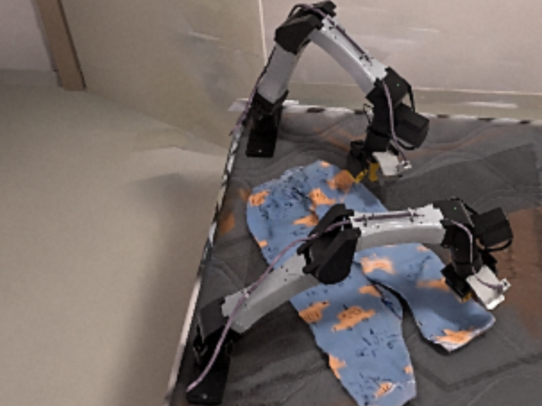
### Give me the depth of the spot at pixel 170,176. Use a full sentence.
Looking through the camera, the spot at pixel 170,176 is about 9.7 feet away.

### Order the spot at pixel 224,372 and the spot at pixel 49,355 by distance to the camera: which is closest? Use a full sentence.
Comparing how far the spot at pixel 224,372 and the spot at pixel 49,355 are from the camera, the nearer is the spot at pixel 224,372.

### the spot at pixel 102,260 further from lens than the spot at pixel 290,199
yes

